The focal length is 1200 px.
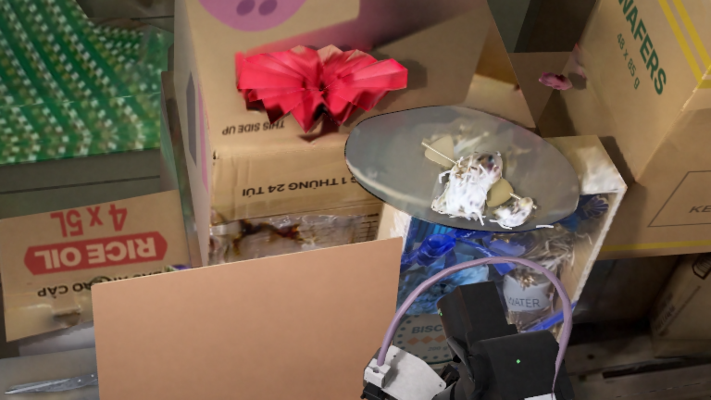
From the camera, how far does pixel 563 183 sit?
53.70 inches

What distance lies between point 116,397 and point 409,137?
1.434 ft

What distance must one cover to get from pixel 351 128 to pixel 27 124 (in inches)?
33.30

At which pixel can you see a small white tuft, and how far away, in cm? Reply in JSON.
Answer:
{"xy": [524, 206], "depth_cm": 131.9}

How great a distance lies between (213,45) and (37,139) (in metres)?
0.675

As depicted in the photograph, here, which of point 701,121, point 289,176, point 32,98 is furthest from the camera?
point 32,98

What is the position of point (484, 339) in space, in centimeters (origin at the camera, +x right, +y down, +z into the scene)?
(12.0, 12.9, 111.2)

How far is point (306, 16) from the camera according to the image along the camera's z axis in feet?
4.972

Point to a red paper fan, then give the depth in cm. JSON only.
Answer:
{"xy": [292, 83], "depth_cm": 141.3}

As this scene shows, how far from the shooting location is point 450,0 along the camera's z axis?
156.6 centimetres

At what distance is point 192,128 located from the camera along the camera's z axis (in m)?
1.546

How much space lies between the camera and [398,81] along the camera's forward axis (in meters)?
1.392

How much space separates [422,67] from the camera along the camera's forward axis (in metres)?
1.484

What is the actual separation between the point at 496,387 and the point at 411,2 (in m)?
0.670

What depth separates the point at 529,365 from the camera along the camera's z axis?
3.425 ft

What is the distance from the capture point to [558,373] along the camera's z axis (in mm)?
1046

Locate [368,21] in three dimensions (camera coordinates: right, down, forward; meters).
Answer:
(0.017, -0.226, 1.523)

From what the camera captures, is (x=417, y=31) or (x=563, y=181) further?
(x=417, y=31)

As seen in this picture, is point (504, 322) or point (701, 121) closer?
point (504, 322)

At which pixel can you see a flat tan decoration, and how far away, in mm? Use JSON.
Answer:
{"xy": [501, 196], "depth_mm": 1330}
